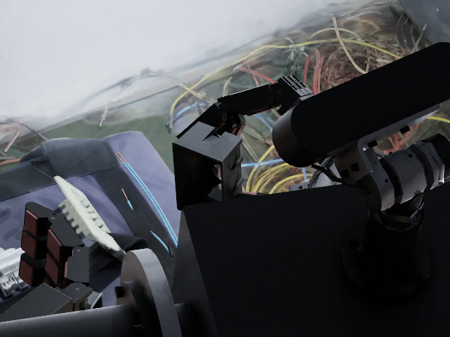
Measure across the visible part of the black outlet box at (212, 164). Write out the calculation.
Physical size ≈ 7.1 cm
Opposite edges: (174, 167), (240, 162)
Size in the image = √((240 − 174)² + (167 − 162)²) = 66 px
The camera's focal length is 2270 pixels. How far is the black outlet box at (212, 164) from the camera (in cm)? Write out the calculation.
Distance from the camera = focal length × physical size / size in the image = 2270 × 7.1 / 66 = 244.2 cm
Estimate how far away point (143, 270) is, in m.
1.818
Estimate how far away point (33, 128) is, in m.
3.143
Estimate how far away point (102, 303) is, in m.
2.534
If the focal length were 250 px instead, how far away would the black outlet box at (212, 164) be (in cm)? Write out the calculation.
Distance from the camera = focal length × physical size / size in the image = 250 × 7.1 / 66 = 26.9 cm
